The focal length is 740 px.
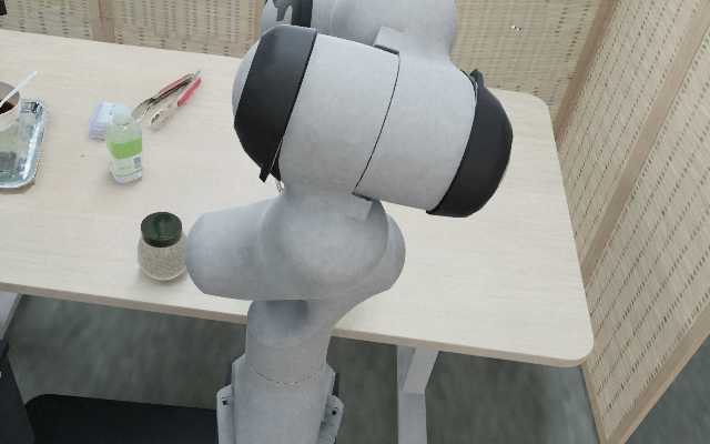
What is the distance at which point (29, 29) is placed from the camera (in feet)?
7.552

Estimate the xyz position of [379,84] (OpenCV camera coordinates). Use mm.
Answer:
(18, -97, 527)

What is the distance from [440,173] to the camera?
0.541 metres

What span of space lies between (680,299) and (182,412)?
43.72 inches

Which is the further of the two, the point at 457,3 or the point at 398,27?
the point at 457,3

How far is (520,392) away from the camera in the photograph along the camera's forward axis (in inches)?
80.81

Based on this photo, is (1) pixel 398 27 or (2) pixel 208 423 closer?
(1) pixel 398 27

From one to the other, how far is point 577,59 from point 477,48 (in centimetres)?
34.0

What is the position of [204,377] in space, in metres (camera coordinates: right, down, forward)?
(-0.395, 0.409, 1.954)

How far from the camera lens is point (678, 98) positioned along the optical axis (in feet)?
5.445

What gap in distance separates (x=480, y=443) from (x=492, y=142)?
1536 mm

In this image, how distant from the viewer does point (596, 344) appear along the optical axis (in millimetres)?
2001

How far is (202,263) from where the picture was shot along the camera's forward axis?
810 millimetres

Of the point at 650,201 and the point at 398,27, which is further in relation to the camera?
the point at 650,201

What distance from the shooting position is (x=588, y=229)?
6.930ft

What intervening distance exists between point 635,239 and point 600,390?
16.41 inches

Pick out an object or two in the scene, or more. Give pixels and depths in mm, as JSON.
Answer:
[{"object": "glass jar", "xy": [164, 259], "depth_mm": 1198}, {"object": "clear bottle", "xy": [118, 149], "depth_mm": 1332}]

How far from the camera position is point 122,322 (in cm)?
204.3
